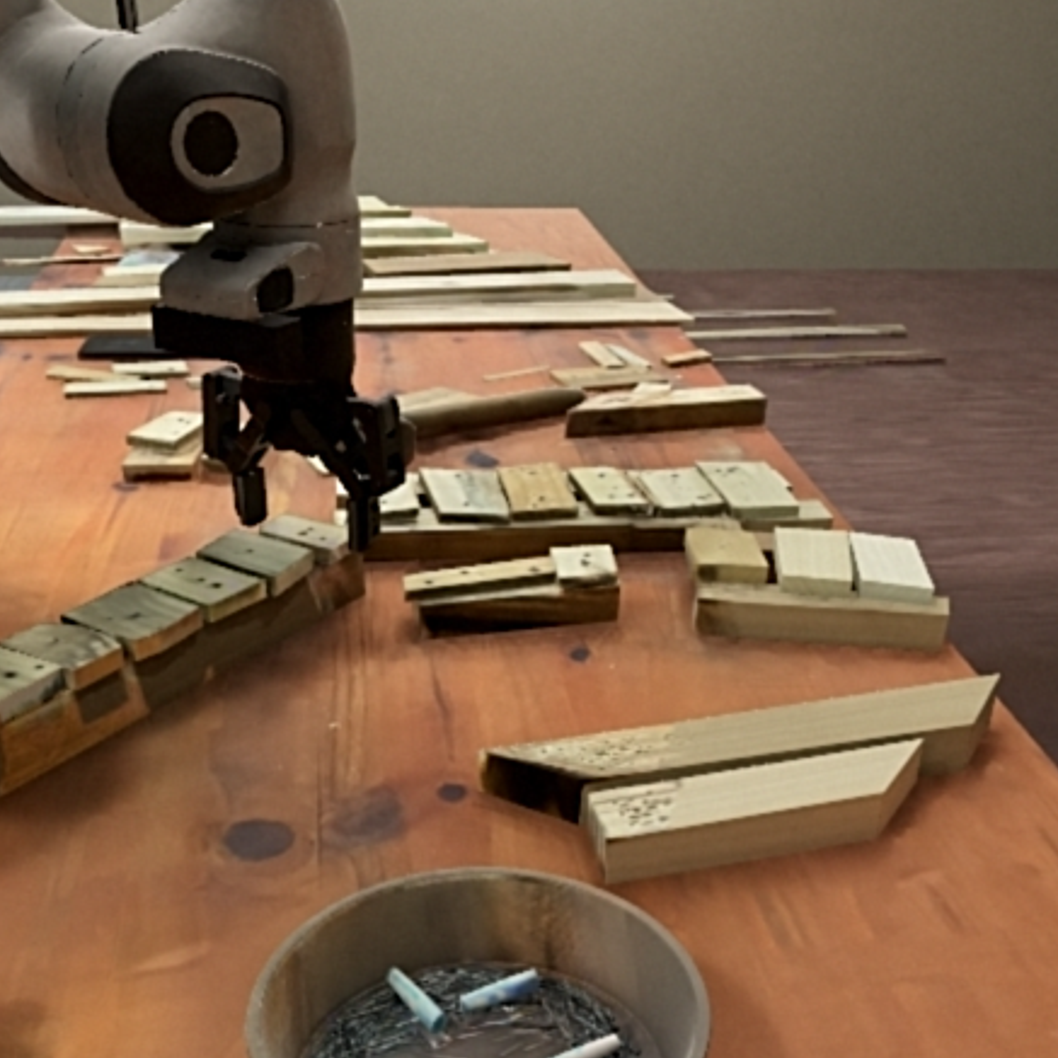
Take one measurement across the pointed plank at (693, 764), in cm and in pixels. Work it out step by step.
Real span ~ 28.1 cm
Opposite edges: (491, 794), (989, 721)
Span in the image = sqrt((989 - 491)**2 + (794 - 721)**2) = 503 px
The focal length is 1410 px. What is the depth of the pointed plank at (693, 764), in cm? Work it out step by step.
Distance = focal length * real span / span in the image = 1410 * 28.1 / 503 = 78.8 cm
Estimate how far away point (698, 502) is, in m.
1.07
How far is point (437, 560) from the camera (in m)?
1.04
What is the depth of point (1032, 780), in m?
0.80
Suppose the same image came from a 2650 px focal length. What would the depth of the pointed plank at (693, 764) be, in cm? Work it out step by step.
Distance = focal length * real span / span in the image = 2650 * 28.1 / 503 = 148.0 cm
